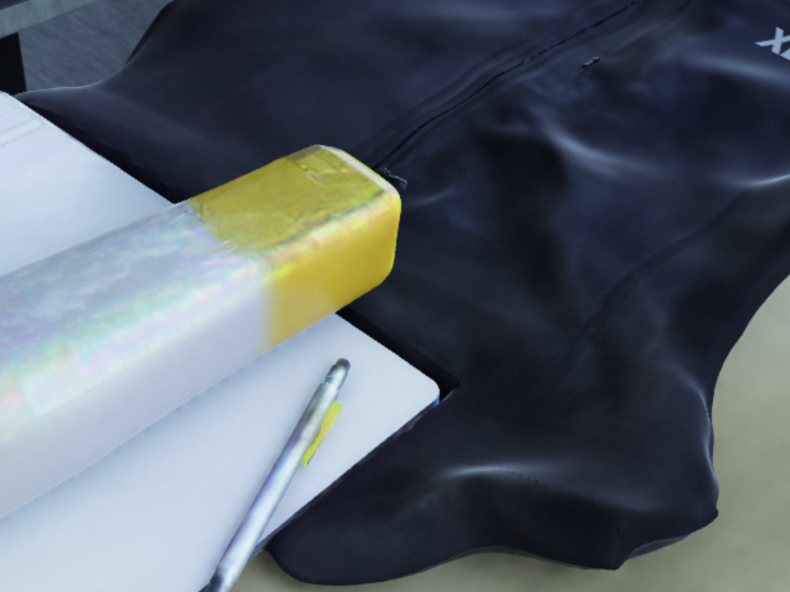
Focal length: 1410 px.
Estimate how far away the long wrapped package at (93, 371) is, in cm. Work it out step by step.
Physical size ~ 7.5 cm
Edges: (29, 263), (132, 436)
Size in the image = sqrt((132 - 29)**2 + (436 - 263)**2) = 201 px
Depth = focal length * physical size / size in the image = 1410 * 7.5 / 201 = 52.6 cm
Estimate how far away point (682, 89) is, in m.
0.762
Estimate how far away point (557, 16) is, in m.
0.815
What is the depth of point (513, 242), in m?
0.663
